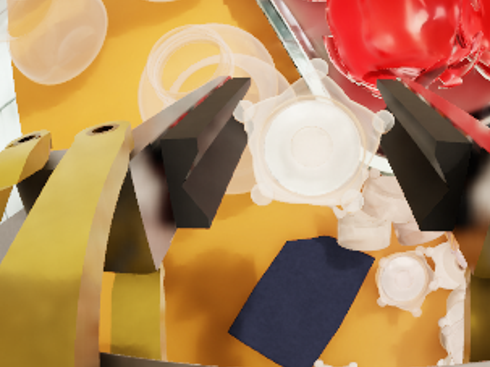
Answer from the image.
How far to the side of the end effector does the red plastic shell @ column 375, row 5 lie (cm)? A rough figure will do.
5cm to the right
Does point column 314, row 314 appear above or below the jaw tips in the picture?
below
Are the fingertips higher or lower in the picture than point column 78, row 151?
higher
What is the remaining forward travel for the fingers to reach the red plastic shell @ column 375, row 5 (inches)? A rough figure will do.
6in
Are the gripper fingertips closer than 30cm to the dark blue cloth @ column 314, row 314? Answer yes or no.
yes
